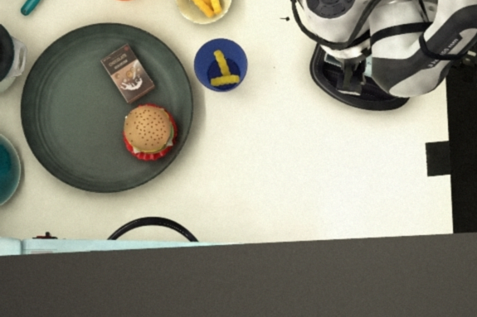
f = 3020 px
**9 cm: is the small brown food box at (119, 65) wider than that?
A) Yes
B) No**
B

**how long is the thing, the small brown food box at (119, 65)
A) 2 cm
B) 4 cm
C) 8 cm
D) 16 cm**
C

